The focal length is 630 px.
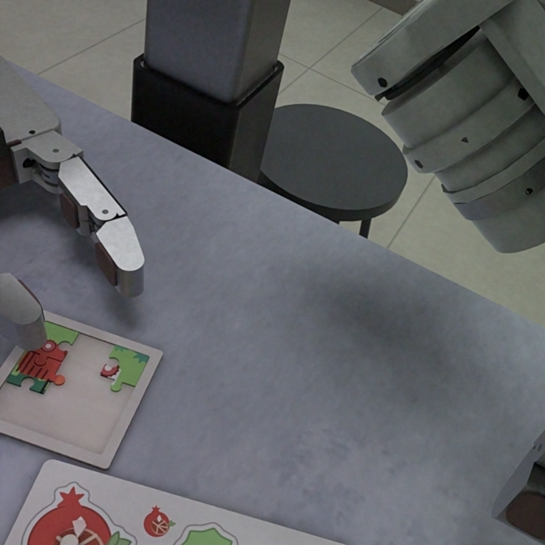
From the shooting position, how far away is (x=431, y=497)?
1.592ft

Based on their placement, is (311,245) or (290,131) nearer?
(311,245)

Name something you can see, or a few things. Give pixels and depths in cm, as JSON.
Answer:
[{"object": "fruit peg puzzle board", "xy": [135, 500], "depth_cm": 43.1}, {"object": "wooden puzzle board", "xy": [92, 440], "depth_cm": 45.8}]

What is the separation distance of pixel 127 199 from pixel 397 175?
2.353ft

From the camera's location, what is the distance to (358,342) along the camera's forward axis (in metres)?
0.571

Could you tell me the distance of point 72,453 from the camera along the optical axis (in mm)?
446

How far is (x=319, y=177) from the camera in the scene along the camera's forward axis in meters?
1.170

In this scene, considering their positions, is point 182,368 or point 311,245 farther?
point 311,245

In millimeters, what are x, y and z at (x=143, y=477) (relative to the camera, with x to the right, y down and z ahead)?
(-92, 146, 450)

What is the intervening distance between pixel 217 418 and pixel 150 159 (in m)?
0.311

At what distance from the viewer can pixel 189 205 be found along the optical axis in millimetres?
643

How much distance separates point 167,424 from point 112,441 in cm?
4.3

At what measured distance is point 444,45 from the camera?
326 millimetres

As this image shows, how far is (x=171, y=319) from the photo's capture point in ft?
1.789

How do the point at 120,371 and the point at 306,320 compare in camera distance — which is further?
the point at 306,320

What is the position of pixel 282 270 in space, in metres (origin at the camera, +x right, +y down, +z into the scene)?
(0.010, -0.002, 0.611)

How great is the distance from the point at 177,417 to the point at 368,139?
0.926 metres

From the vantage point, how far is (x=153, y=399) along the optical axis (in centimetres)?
49.2
